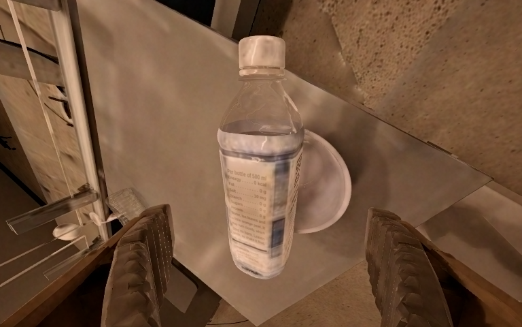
Using the gripper's own axes, the move from the fingertips to the point at (233, 223) is twenty-nine millimetres to the left, twenty millimetres down and twenty-three millimetres forward.
From the end effector fingertips to the point at (243, 185) it is twenty-seven millimetres.
The approach-axis offset between the TCP and the point at (321, 151) is ninety-three millimetres.
